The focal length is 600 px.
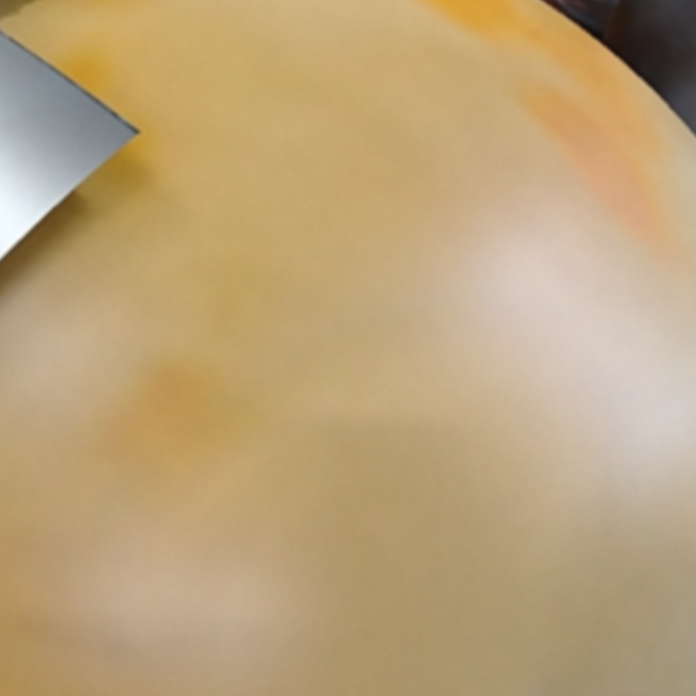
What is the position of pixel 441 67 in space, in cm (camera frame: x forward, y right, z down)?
(11.4, 2.0, -5.8)

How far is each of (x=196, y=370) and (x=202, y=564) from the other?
1.07 inches

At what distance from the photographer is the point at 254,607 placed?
0.073m

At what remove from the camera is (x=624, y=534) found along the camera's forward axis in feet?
0.285

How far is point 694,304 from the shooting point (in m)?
0.106

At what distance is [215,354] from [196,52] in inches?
2.49

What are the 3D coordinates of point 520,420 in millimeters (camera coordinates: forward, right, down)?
(90, 26, 10)

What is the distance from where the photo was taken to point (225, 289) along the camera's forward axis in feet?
0.290

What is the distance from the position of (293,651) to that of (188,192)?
72mm

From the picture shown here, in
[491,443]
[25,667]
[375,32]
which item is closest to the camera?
[25,667]

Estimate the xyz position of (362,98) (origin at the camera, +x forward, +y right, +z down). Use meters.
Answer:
(0.107, 0.004, -0.047)

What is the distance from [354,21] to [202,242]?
0.063 metres

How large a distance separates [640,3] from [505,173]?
0.147 m

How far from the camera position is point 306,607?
0.244 ft

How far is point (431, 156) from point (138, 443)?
0.070 meters

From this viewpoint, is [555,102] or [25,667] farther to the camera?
[555,102]

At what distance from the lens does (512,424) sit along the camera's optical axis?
3.51 inches

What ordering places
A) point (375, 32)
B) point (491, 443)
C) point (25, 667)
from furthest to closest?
1. point (375, 32)
2. point (491, 443)
3. point (25, 667)

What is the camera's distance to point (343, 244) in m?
0.095

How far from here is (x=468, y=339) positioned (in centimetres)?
9.3

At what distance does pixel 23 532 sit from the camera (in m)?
0.071

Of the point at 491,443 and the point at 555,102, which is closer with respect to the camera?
the point at 491,443

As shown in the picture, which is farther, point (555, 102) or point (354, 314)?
point (555, 102)
